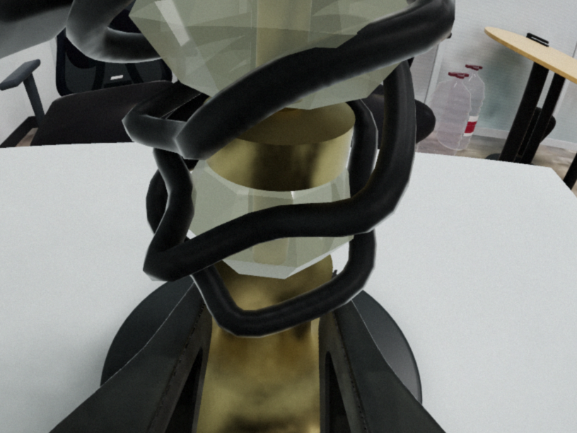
Say the depth of point x=481, y=385.
Roughly 0.147 m.
I'd like the distance from the camera to point x=8, y=356.
It's 0.133 m away.
How far does the camera sit from point x=548, y=180?
Its depth is about 0.300 m.
How far does point x=8, y=356 sit from point x=112, y=143?
Looks like 0.206 m.
Would you say point x=406, y=199 is behind point x=413, y=325, depth-wise, from the camera's view?
Yes.
